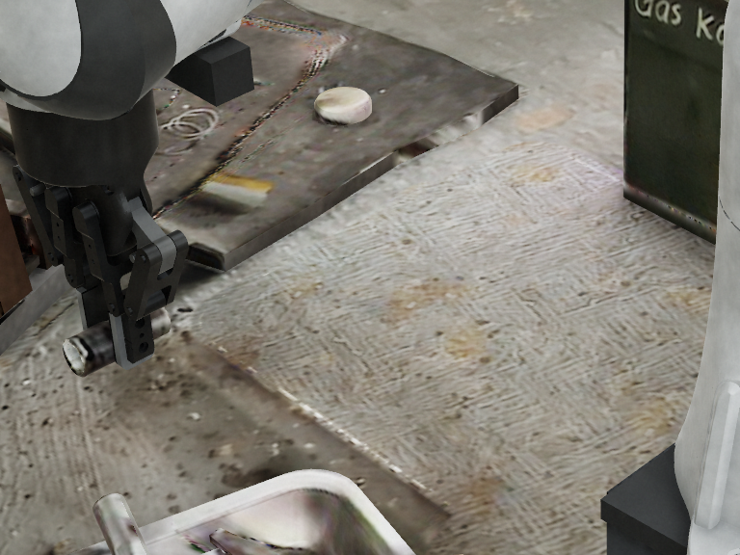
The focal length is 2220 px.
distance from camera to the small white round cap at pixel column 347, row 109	5.2 ft
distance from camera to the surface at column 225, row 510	3.9 ft
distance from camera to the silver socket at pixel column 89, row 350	3.9 ft
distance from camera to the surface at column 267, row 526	4.0 ft
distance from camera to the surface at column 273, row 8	5.7 ft
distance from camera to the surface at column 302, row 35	5.5 ft
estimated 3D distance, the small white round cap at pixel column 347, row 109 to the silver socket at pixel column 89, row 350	1.4 ft
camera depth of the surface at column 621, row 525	3.0 ft
